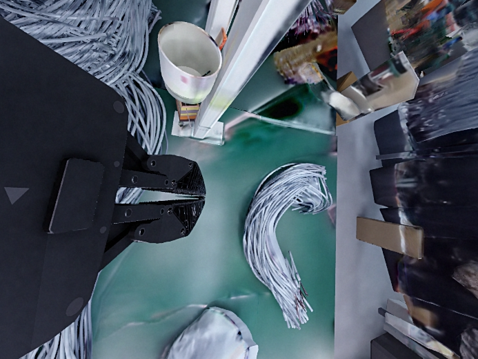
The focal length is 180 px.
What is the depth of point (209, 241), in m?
0.53
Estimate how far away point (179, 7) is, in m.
0.56
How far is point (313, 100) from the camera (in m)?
0.78
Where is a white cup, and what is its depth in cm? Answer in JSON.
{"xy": [181, 52], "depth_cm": 27.6}
